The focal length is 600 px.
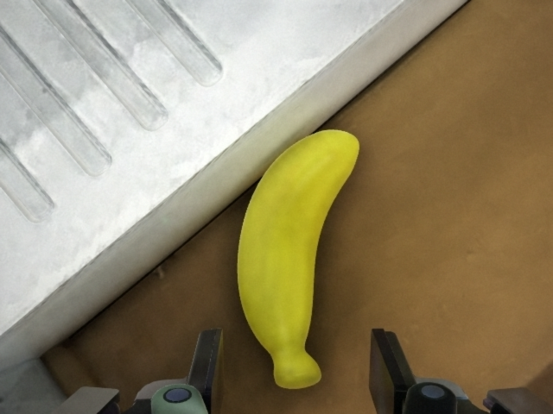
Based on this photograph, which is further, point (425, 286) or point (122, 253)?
point (425, 286)

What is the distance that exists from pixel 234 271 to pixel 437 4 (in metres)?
0.13

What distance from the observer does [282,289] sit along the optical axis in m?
0.21

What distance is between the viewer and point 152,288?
247mm

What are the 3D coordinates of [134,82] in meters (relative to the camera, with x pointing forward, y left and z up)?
(0.155, 0.037, 0.032)

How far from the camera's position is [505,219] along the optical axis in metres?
0.24

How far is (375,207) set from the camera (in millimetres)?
246

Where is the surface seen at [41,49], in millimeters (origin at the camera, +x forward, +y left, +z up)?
(153, 60, 40)

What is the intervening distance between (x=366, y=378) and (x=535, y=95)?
0.14 metres

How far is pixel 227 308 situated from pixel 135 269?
0.04m

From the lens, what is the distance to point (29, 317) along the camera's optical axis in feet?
0.50

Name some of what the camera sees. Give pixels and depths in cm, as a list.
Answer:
- yellow banana (315, 179): 22.2 cm

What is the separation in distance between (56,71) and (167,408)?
8.8cm

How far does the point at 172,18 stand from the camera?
0.16 m

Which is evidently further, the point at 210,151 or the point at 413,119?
the point at 413,119

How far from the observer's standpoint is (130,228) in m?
0.15

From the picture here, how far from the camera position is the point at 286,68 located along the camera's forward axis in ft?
0.51

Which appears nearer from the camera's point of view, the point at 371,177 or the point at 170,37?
the point at 170,37
